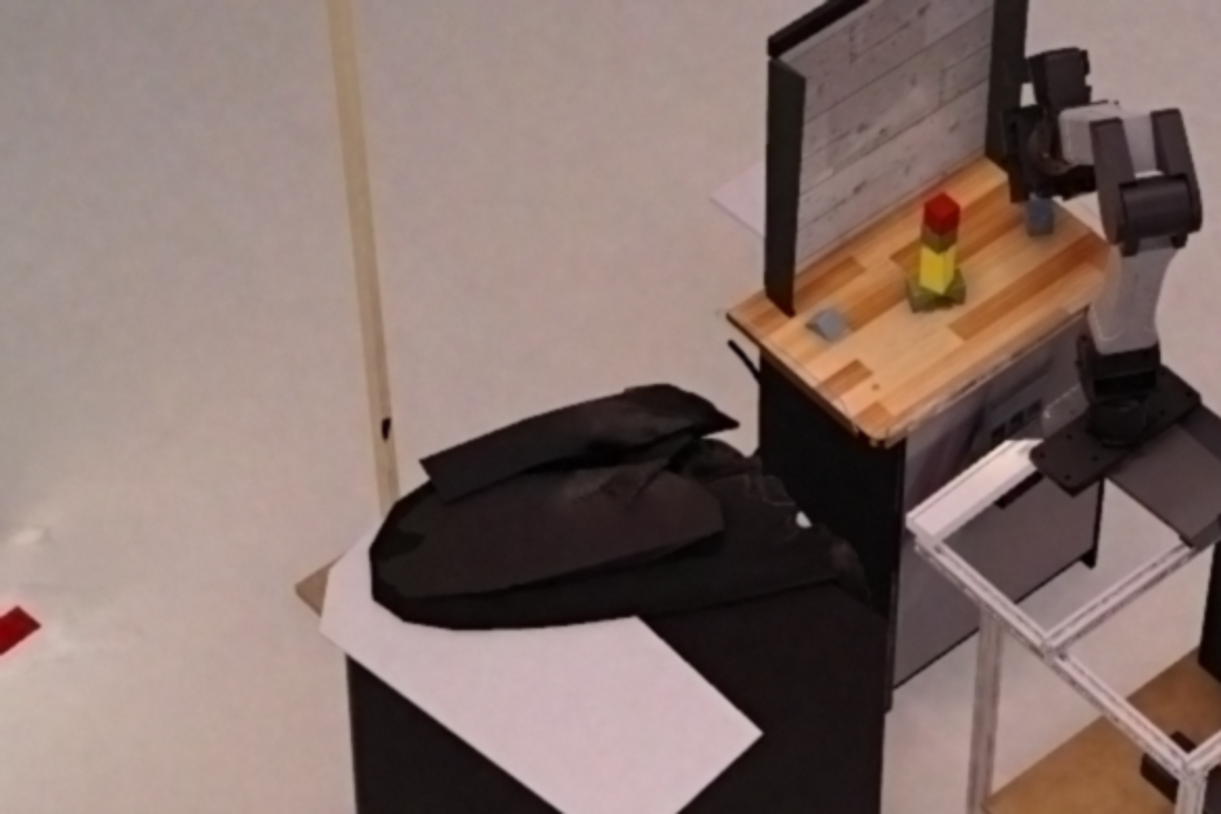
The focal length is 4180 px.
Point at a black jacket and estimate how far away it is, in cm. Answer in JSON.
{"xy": [547, 491], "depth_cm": 446.0}
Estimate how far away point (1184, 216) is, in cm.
414.7
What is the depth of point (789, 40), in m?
4.34
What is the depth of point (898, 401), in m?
4.54
